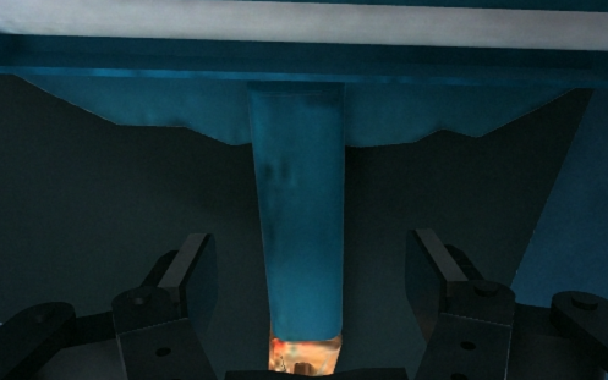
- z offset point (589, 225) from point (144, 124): 5.4 cm
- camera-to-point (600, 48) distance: 12.6 cm
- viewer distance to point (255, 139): 14.7 cm
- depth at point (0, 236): 19.8 cm
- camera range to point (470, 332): 8.6 cm
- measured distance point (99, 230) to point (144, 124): 6.8 cm
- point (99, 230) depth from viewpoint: 19.7 cm
